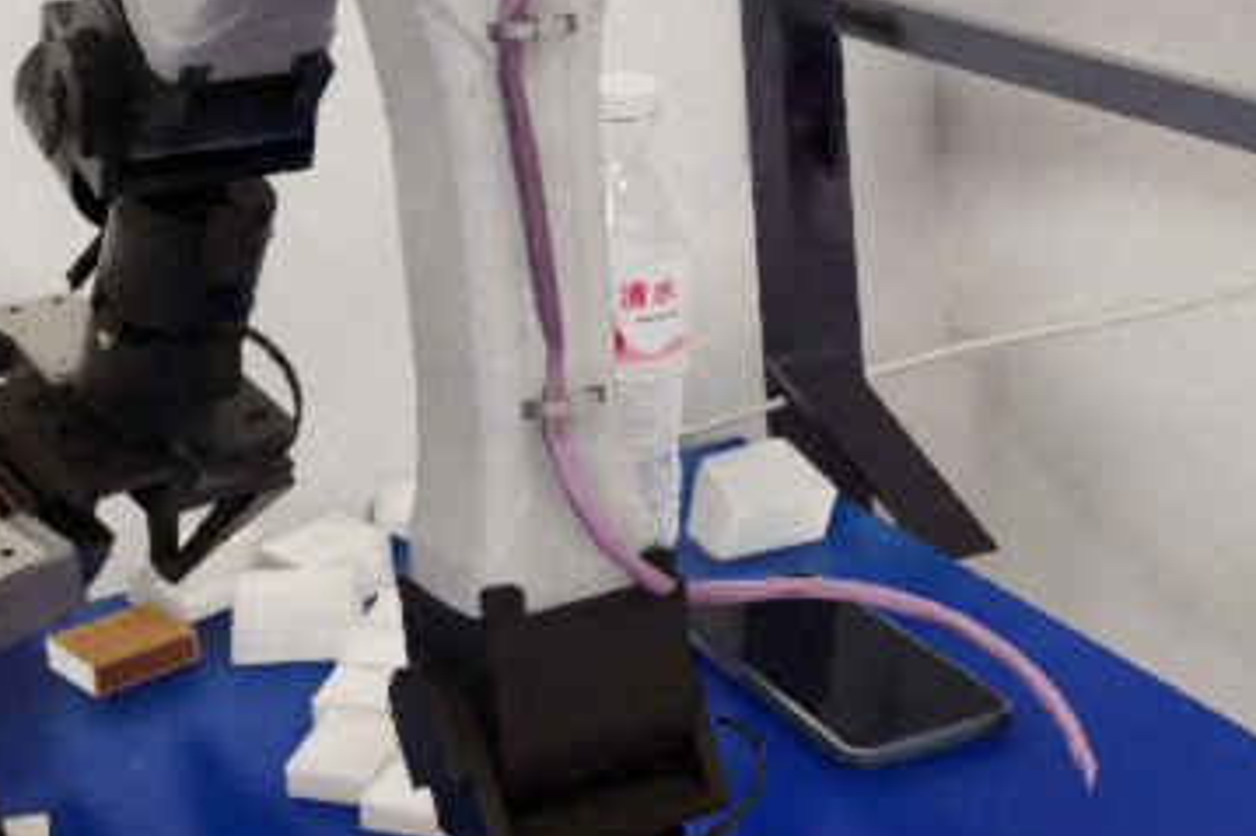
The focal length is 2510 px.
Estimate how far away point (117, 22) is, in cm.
83.8
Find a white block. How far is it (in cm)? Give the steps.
Pixel: (750, 512)
Edge pixels: (689, 512), (829, 481)
Span in pixels = √((829 - 689)² + (512 - 481)²) = 143 px
Real span ≈ 6.9 cm
Distance from the camera = focal length × real span / span in pixels = 2510 × 6.9 / 143 = 121.1 cm
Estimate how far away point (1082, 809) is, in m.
1.007
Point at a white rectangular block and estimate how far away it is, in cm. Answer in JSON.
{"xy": [348, 764], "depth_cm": 98.4}
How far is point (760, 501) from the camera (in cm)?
119.3
